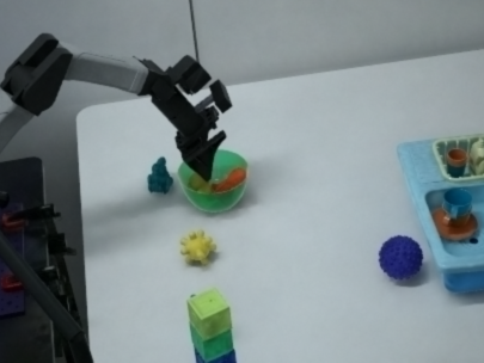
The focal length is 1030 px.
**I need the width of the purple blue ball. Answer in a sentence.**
The physical width of the purple blue ball comes out to 0.08 m.

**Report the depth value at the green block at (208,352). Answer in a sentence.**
The green block at (208,352) appears at a camera distance of 1.73 m.

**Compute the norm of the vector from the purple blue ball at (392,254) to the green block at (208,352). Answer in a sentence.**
A string stretched from the purple blue ball at (392,254) to the green block at (208,352) would measure 0.44 m.

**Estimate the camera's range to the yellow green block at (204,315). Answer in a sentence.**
The yellow green block at (204,315) is at a depth of 1.69 m.

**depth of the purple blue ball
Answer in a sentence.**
The estimated depth of the purple blue ball from the camera is 1.98 m.

